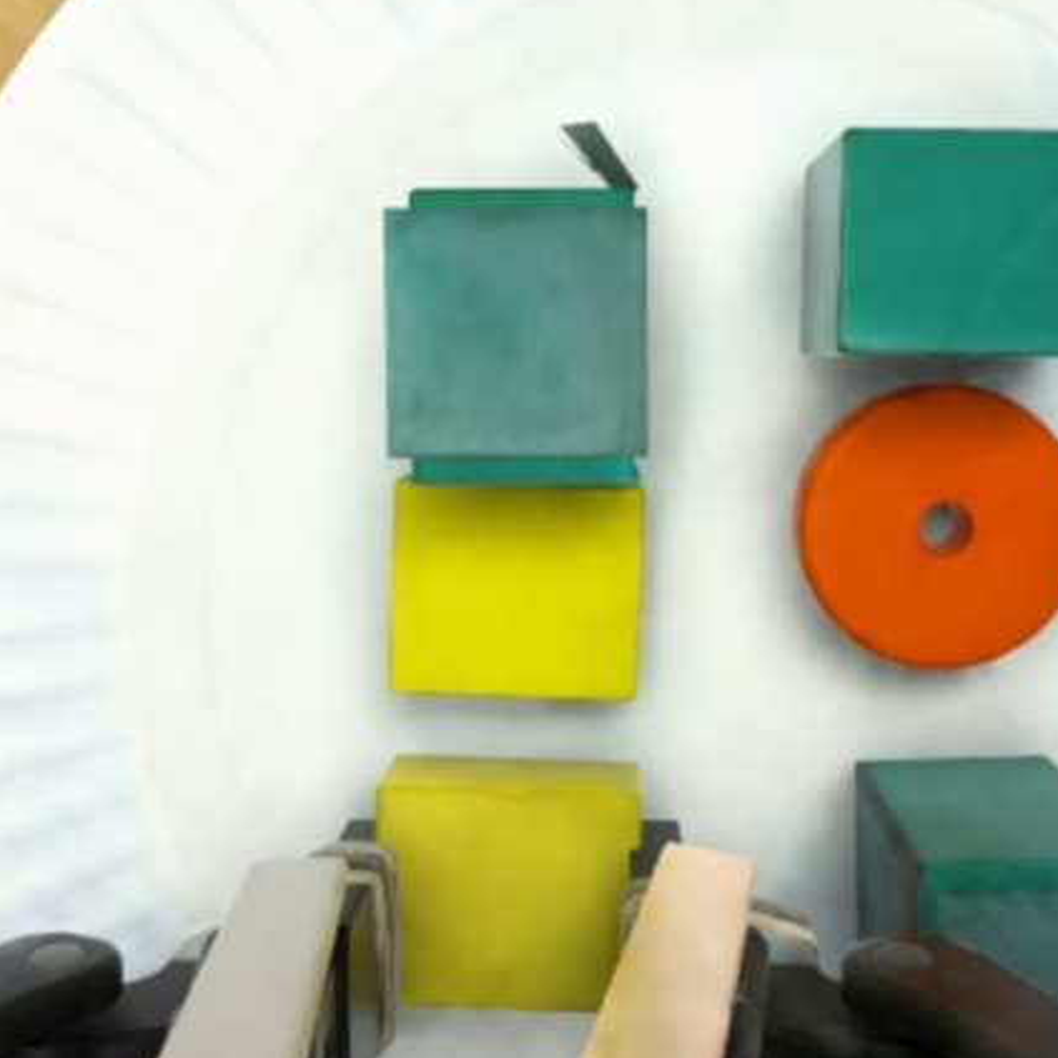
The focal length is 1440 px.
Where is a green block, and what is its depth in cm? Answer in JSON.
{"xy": [923, 226], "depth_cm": 15.8}
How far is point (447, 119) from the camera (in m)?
0.188
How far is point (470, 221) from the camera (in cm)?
16.1
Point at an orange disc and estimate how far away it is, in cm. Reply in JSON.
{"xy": [878, 470], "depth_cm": 18.2}
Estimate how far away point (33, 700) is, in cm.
18.4
